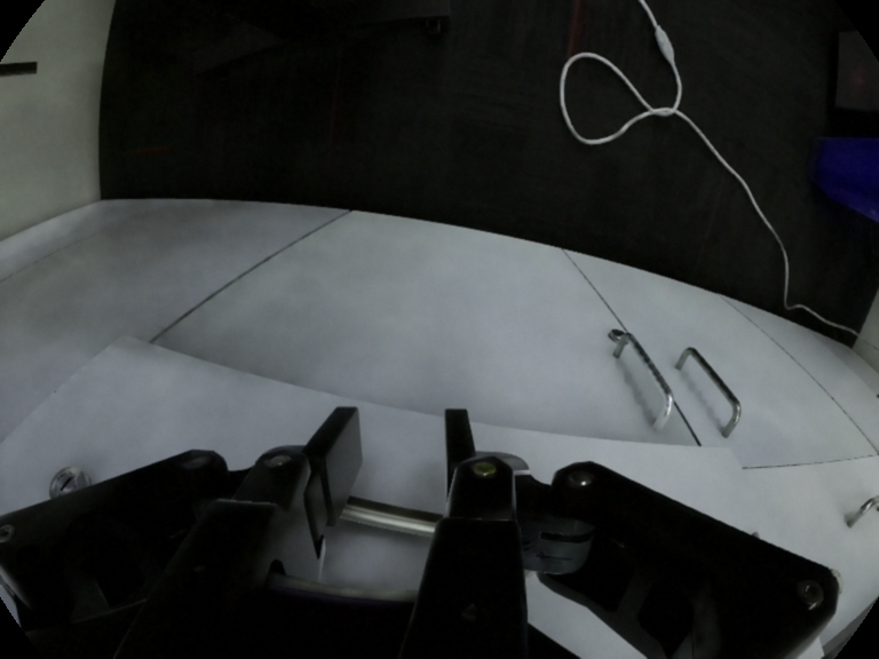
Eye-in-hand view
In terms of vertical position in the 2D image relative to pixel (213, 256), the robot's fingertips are further down.
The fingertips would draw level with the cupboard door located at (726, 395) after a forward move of 11.0 cm.
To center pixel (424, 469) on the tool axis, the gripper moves 0.6 cm right and 2.9 cm down.
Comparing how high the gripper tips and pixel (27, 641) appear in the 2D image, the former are higher.
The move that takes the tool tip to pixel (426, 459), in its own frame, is 0.7 cm right, 2.7 cm down and 3.4 cm forward.
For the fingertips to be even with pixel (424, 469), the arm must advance 2.8 cm.
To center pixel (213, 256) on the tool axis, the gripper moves 26.7 cm left and 9.0 cm up.
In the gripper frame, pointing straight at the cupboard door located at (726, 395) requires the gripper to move down.
